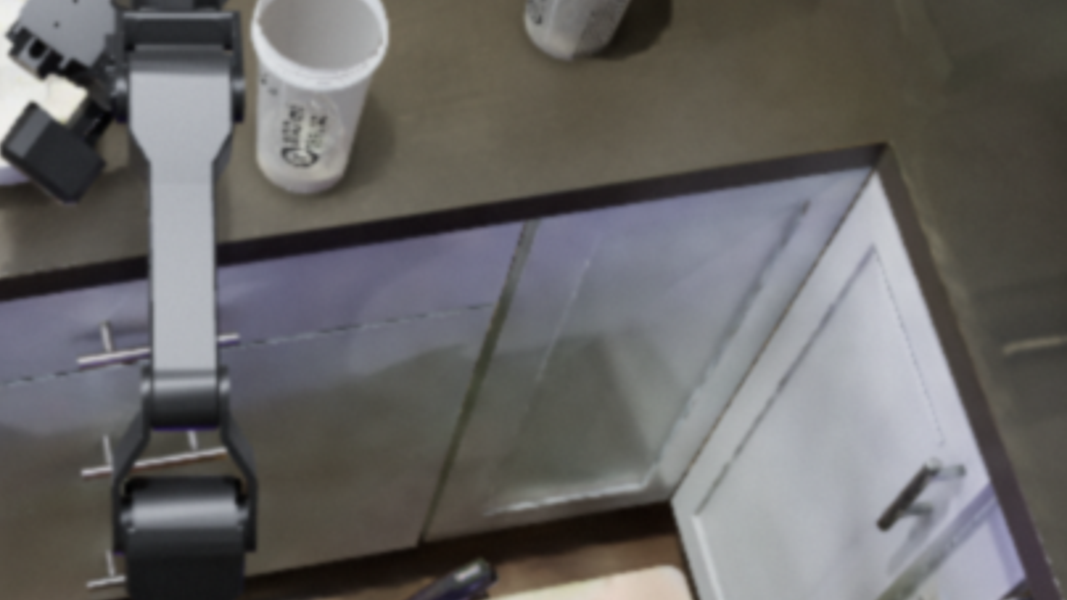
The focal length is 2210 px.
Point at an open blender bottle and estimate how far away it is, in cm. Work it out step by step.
Location: (331, 33)
Opposite edges: (258, 79), (372, 79)
Size in the image = 372 − 258 = 114 px
Real size ≈ 8.0 cm
Depth = focal length × real size / size in the image = 2210 × 8.0 / 114 = 155.1 cm
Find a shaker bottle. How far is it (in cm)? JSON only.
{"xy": [574, 25], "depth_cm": 167.7}
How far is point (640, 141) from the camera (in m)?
1.70
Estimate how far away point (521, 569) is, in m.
2.53
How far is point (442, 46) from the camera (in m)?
1.73
